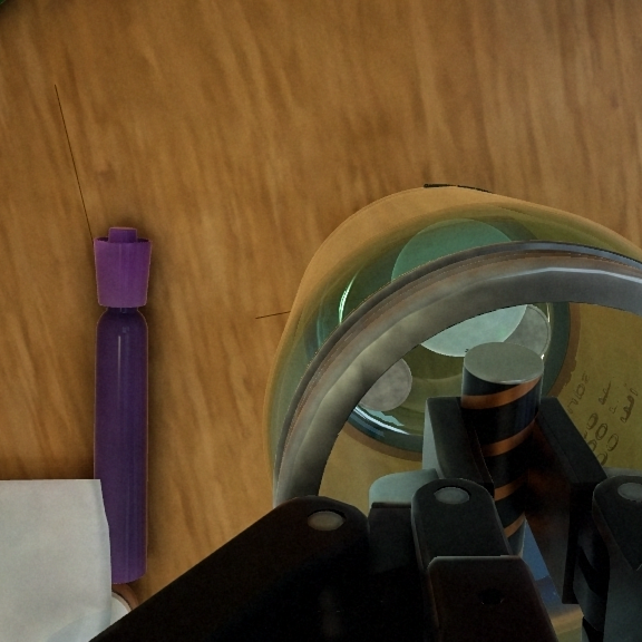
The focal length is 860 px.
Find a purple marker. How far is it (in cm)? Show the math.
Pixel: (128, 449)
Edges: (120, 307), (120, 582)
Size in the image = 582 - 307 = 275 px
Real size ≈ 9.5 cm
Depth = focal length × real size / size in the image = 860 × 9.5 / 275 = 29.7 cm
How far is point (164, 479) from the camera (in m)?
0.309
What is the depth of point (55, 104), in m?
0.283
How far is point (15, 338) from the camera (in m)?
0.298
